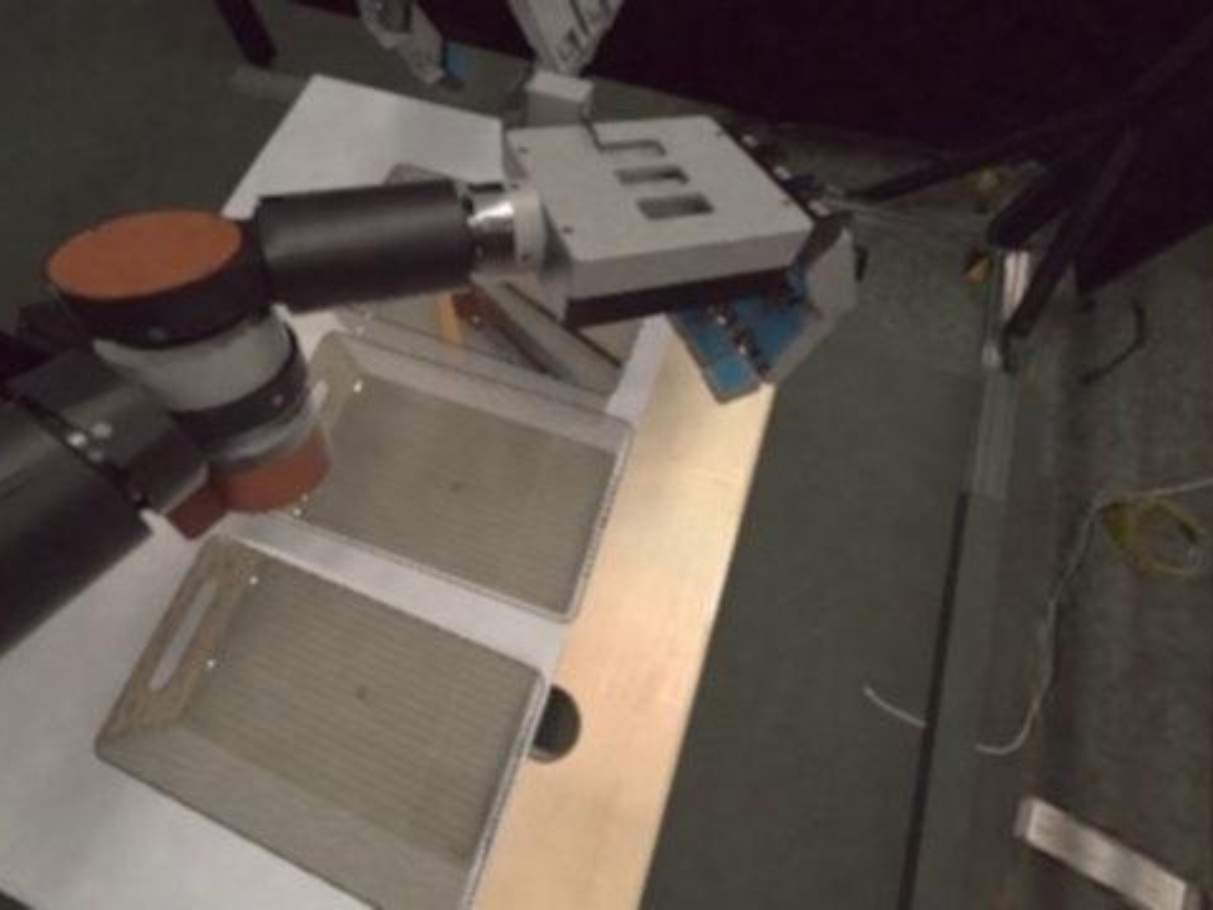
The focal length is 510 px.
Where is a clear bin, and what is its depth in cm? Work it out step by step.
Position in the image: (395, 719)
Edge pixels: (144, 652), (505, 804)
Span in pixels = √((505 − 144)² + (804 − 652)²) = 392 px
Actual span ≈ 27.6 cm
Distance = focal length × actual span / span in pixels = 510 × 27.6 / 392 = 35.9 cm
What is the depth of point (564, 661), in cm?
42.9
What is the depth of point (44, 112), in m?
1.569
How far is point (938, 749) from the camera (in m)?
0.919
